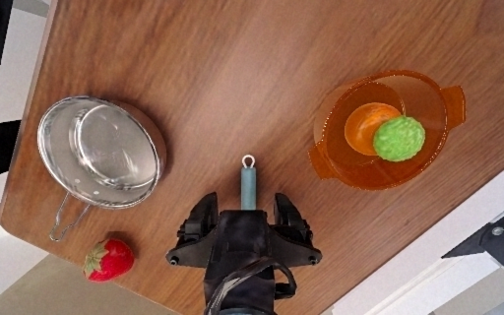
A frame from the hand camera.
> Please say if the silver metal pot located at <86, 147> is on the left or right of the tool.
left
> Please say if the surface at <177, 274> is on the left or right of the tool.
left
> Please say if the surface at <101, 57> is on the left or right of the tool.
left
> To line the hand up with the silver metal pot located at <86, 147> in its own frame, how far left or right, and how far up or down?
15.1 cm left, 5.1 cm up
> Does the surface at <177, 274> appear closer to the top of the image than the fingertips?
no
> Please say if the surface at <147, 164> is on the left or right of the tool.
left
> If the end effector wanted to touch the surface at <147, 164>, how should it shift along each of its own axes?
9.6 cm left, 3.4 cm up, 1.3 cm forward
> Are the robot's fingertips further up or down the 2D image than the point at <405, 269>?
up
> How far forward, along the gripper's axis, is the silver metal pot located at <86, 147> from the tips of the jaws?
1.5 cm
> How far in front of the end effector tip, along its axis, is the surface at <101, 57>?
1.5 cm
